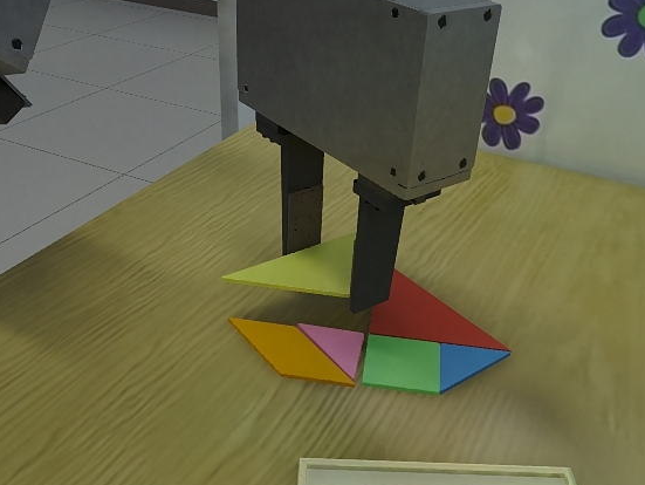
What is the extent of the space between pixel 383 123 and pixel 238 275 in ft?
0.48

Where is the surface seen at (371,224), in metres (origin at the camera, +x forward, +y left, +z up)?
(0.358, -0.025, 0.009)

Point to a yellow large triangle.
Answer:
[303, 272]

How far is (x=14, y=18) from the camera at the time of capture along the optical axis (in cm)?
32.0

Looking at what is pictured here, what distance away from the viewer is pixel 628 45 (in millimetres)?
553

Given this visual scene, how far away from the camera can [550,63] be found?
0.59 meters

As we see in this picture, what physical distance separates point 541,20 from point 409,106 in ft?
1.14

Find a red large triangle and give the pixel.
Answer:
[406,305]

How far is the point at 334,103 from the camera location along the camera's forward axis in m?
0.34

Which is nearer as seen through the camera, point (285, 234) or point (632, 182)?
point (285, 234)

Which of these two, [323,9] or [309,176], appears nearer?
[323,9]

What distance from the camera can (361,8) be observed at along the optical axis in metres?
0.30

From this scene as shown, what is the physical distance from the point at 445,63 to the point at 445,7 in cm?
2.2

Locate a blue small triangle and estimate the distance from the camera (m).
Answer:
(454,369), 0.388 m

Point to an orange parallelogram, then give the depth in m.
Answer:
(290, 348), 0.397 m

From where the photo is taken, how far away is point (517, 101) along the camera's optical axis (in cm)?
62.3

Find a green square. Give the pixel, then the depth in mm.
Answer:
[422, 367], 388 mm

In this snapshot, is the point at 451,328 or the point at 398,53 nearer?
the point at 398,53

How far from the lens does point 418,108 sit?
0.29 metres

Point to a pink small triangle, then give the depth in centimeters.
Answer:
(348, 354), 39.5 centimeters

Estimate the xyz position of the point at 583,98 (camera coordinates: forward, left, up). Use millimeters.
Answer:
(592, -224, 123)

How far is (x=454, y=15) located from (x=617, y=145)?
380 mm

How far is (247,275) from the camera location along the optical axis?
40.9 cm
